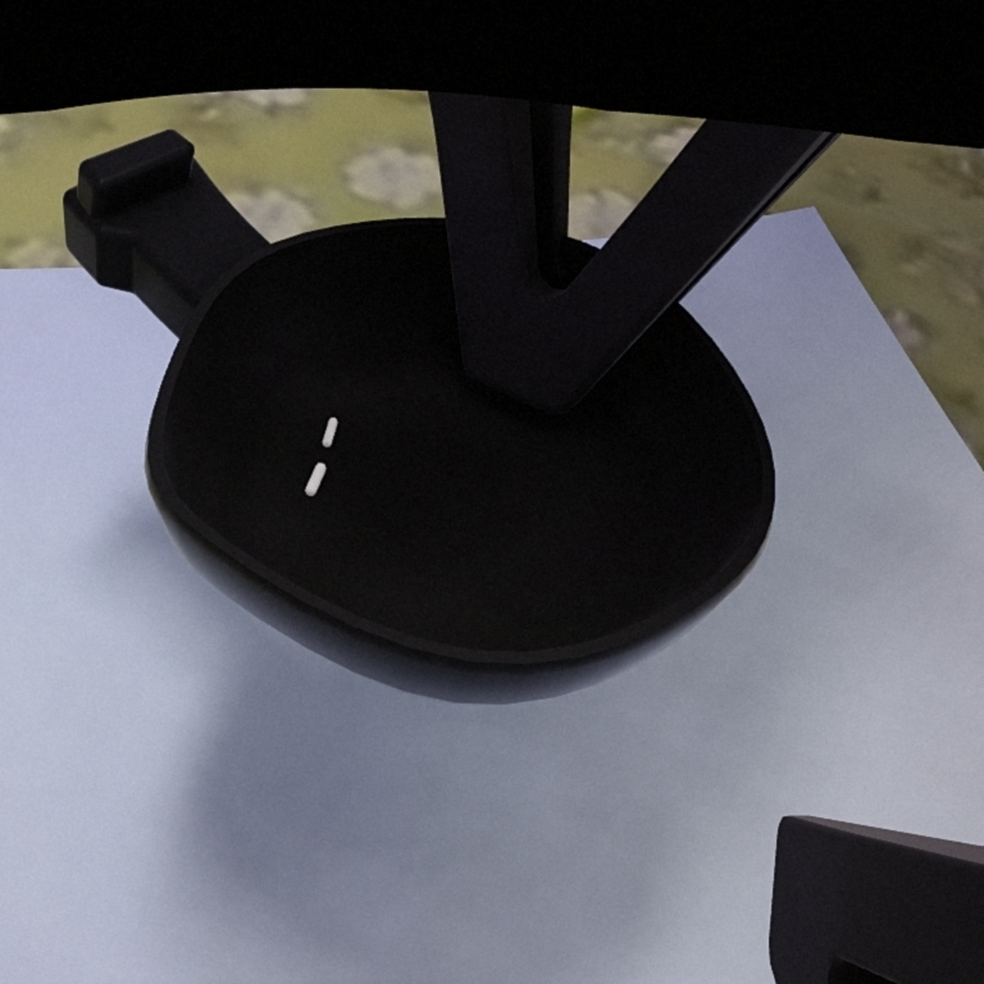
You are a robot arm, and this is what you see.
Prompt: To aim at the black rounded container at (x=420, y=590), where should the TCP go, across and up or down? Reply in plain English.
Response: Roughly 15 mm right and 14 mm up.

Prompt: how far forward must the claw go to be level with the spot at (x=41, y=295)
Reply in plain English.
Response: Something like 168 mm.

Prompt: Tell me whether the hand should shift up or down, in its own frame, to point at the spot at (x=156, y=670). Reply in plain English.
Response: The gripper should go down.

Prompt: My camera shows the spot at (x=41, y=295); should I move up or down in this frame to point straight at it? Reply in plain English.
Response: Looks like up.

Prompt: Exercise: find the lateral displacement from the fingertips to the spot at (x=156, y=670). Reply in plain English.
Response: About 23 mm left.

